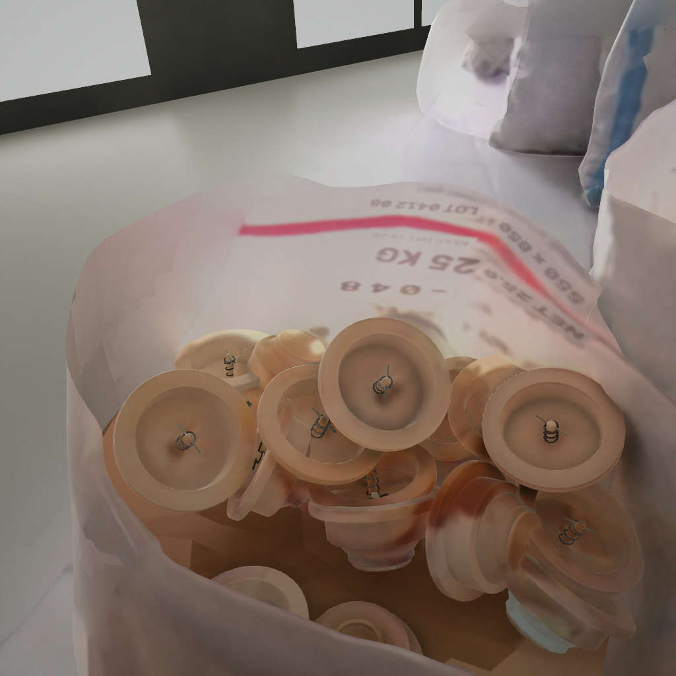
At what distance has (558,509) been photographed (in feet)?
1.31

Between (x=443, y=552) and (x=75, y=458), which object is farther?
(x=75, y=458)

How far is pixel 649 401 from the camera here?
0.34 m

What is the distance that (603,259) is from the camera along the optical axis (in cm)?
40.7

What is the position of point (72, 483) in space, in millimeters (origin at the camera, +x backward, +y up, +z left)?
(-430, -97, 177)

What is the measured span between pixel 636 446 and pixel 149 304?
1.310 feet

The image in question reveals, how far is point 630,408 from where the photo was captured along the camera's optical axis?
363mm

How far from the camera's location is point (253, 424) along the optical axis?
379mm

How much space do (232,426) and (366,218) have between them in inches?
7.07

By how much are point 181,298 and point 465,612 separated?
33.6 centimetres

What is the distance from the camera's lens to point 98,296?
52.6 centimetres

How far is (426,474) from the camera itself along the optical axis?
38.0cm

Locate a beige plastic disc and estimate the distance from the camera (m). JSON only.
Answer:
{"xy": [541, 408], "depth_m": 0.407}

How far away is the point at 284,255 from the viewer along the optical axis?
483mm

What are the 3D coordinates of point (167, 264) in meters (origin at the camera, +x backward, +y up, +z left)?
(-0.519, 0.059, 0.137)

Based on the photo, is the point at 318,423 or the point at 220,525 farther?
the point at 220,525

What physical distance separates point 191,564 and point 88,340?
22.0cm

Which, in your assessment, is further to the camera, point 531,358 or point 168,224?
point 168,224
